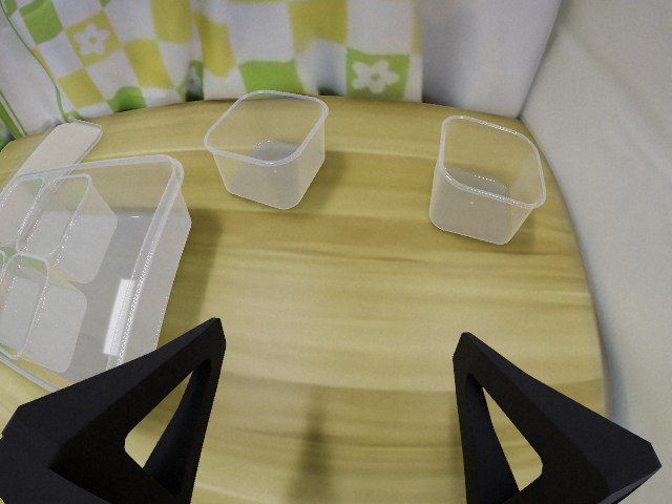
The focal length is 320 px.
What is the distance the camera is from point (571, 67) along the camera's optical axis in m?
0.219

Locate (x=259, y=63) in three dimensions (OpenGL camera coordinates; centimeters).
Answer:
(-8.6, 21.2, -30.4)

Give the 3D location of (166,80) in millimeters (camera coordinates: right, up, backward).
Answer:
(-216, 219, -320)

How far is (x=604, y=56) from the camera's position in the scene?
0.174 meters

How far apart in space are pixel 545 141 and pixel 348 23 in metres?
0.254

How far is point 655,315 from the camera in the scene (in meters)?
0.145

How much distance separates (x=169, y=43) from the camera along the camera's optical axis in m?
0.280

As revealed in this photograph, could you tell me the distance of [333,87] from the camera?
1.139ft

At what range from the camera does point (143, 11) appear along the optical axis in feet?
0.778

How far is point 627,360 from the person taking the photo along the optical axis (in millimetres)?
166

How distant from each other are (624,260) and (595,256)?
0.113 ft

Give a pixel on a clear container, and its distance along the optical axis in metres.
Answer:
(60, 210), 0.242 metres

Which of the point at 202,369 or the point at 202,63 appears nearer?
the point at 202,369

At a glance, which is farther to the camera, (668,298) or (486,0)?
(486,0)

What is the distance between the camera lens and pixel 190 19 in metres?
0.258

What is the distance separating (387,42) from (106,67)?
36.3cm

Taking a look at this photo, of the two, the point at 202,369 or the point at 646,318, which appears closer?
the point at 202,369

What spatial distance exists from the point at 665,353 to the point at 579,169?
7.58 inches
